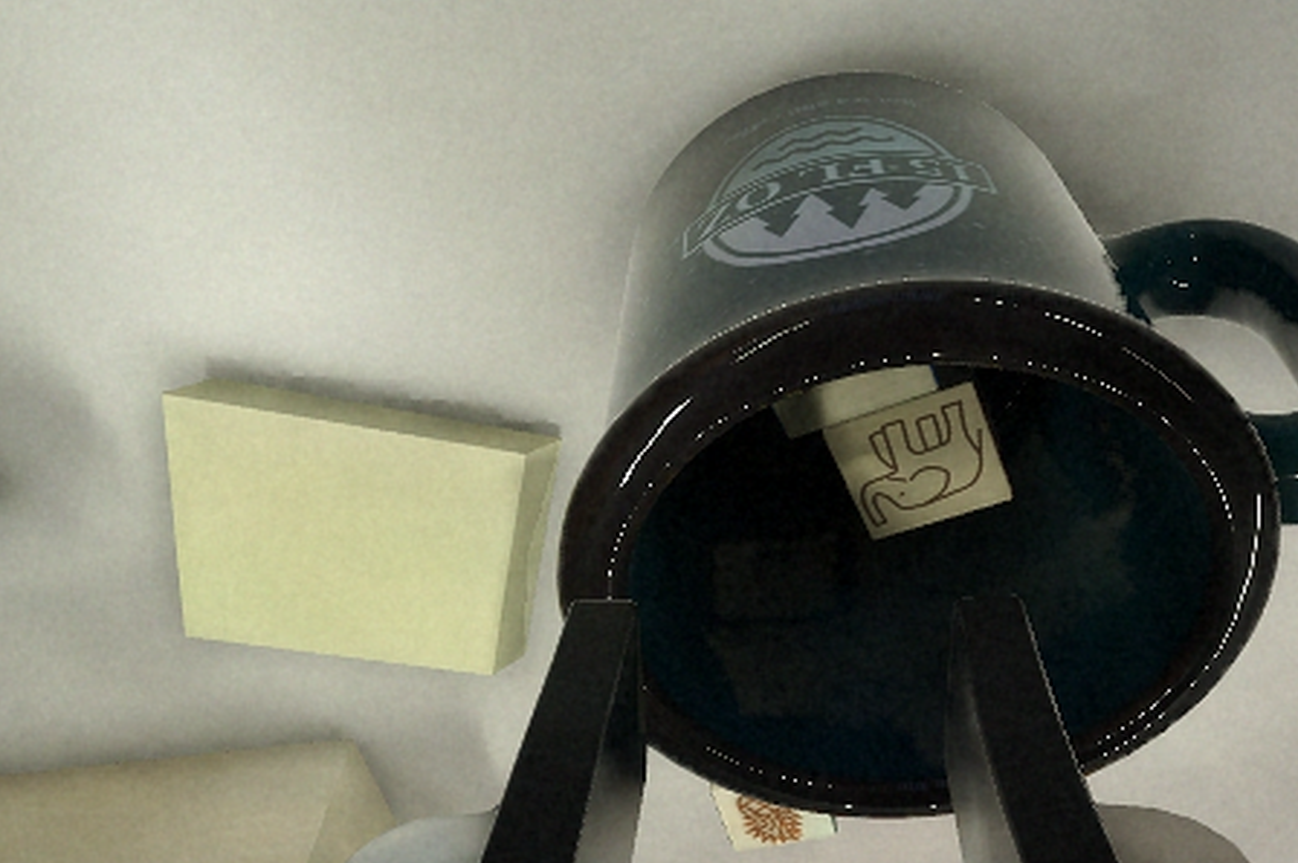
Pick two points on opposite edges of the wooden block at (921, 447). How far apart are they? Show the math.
Real size ≈ 3.0 cm
Endpoints: (840, 472), (993, 426)
Size in the image = √((993 − 840)² + (472 − 426)²) = 160 px
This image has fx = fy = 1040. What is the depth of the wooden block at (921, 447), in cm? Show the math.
Depth = focal length × real size / size in the image = 1040 × 3.0 / 160 = 19.5 cm
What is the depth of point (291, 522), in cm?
24.2
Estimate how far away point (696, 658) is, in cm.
17.2
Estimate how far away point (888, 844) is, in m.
0.343
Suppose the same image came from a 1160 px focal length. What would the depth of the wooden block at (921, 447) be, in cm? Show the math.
Depth = focal length × real size / size in the image = 1160 × 3.0 / 160 = 21.8 cm
